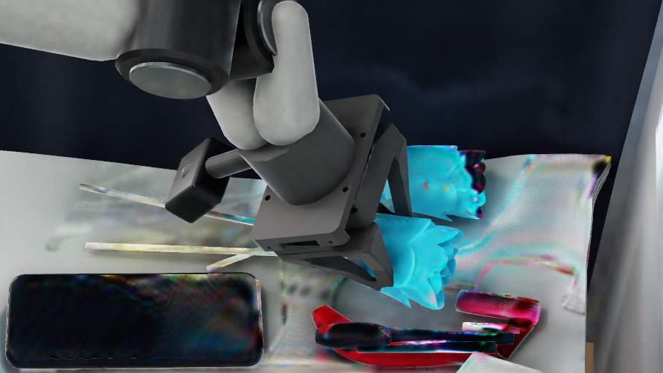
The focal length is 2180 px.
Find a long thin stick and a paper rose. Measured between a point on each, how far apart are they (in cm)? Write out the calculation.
Long thin stick: pixel (249, 252), depth ≈ 141.8 cm
Paper rose: pixel (426, 267), depth ≈ 134.6 cm
Gap in the image plane ≈ 10.7 cm
Depth gap = 141.8 - 134.6 = 7.2 cm
Total distance = sqrt(gap in the image plane^2 + depth gap^2) = sqrt(10.7^2 + 7.2^2) = 12.9 cm
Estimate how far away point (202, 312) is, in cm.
138.4
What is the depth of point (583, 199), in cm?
144.7
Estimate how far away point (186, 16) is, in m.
1.19
